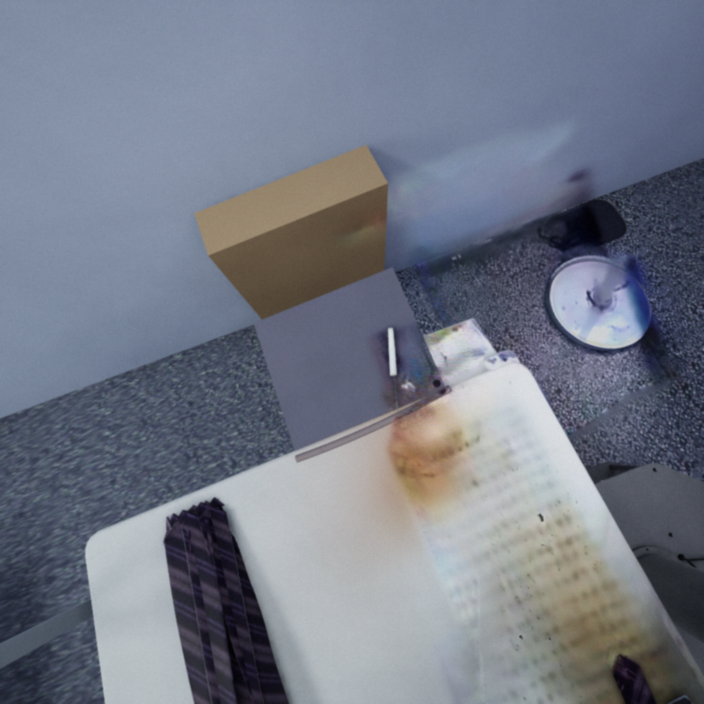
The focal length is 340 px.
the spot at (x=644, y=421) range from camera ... 57.2 inches.
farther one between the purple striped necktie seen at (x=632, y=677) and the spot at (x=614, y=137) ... The spot at (x=614, y=137).
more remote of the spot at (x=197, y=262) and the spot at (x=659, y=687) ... The spot at (x=197, y=262).
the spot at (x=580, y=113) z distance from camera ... 45.9 inches.
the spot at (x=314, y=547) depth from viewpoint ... 23.3 inches.
